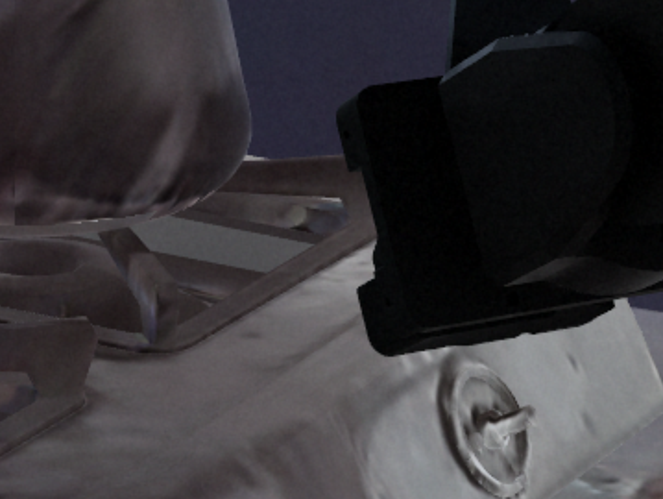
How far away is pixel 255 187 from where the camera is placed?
1.426 meters

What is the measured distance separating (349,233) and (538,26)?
46.2 centimetres

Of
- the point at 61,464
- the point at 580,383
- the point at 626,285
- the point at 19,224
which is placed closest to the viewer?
the point at 626,285

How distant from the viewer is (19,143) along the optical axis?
1304mm

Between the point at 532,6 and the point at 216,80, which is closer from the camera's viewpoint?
the point at 532,6

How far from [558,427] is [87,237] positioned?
280 mm

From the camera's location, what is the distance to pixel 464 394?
134.3 cm

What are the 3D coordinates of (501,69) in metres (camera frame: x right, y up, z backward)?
(0.042, 0.044, -0.904)

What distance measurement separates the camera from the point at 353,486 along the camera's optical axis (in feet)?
4.135

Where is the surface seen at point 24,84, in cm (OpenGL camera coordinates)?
(-10.9, 5.9, -130.1)

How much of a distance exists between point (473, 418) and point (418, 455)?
0.047m

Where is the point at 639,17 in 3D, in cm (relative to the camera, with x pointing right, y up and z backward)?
(7.2, 5.4, -86.3)

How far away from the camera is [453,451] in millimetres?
1323

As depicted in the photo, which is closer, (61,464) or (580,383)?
(61,464)

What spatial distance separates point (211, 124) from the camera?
134.5 centimetres

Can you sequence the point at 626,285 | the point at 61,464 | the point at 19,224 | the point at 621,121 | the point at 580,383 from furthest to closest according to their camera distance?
1. the point at 580,383
2. the point at 19,224
3. the point at 61,464
4. the point at 626,285
5. the point at 621,121

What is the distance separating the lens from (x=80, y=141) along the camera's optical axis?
1.309 m

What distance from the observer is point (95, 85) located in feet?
4.294

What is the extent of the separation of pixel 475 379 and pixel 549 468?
50 mm

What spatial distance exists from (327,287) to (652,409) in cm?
16.3

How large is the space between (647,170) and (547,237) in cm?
3.8

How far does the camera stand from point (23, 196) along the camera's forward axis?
130.7 cm
